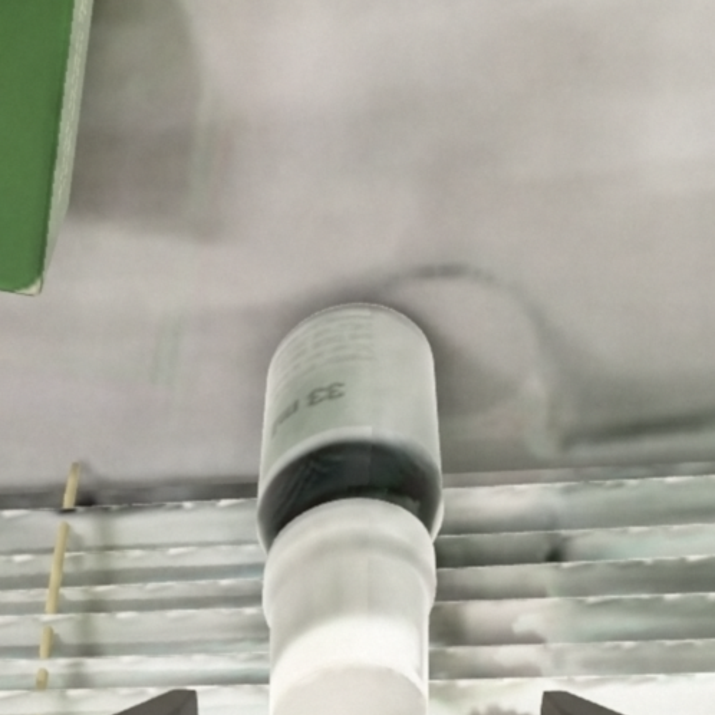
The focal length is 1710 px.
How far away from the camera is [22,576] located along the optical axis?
253 millimetres

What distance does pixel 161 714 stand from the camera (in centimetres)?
15.7

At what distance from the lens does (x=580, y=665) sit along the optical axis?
0.229 m

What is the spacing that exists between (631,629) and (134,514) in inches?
2.96

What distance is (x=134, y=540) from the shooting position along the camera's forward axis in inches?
10.09

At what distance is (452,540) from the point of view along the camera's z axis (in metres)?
0.251

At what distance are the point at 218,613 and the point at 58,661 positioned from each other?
2.3cm

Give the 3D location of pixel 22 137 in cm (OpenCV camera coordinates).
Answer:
(-3.7, -2.4, 18.9)

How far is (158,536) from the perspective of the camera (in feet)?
0.840

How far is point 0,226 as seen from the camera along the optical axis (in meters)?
0.195

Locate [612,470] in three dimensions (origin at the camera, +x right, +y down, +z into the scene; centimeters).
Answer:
(4.0, 1.8, 27.1)

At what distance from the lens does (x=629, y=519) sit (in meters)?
0.255

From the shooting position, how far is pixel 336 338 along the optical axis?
0.803 ft

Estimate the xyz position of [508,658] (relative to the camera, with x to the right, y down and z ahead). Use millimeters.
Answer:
(20, 40, 229)

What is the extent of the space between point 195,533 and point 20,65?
0.302ft
